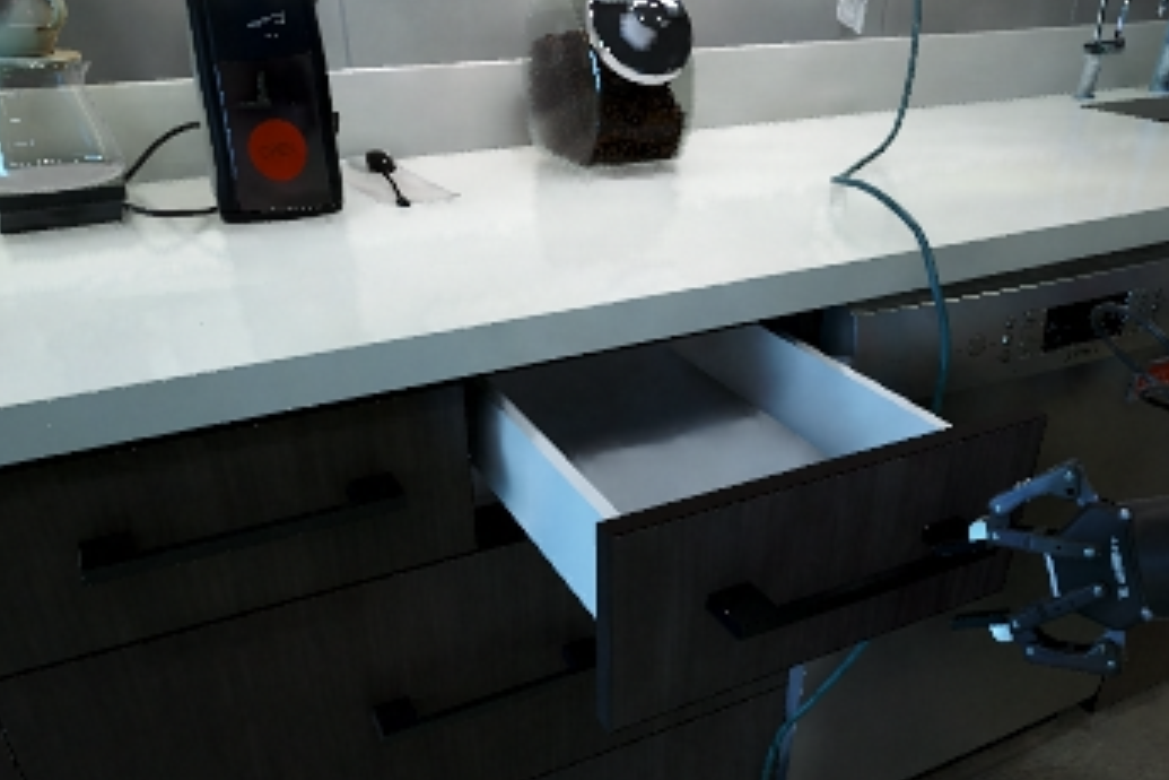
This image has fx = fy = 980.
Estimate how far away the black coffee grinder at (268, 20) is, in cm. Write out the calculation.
Real span: about 11.6 cm
Endpoints: (186, 33), (314, 13)
Span in the image = sqrt((314 - 186)^2 + (33 - 13)^2) = 130 px
Distance from the camera = focal length * real span / span in the image = 980 * 11.6 / 130 = 87.4 cm
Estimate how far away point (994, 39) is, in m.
1.557
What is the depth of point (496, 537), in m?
0.863
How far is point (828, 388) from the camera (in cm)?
87.5
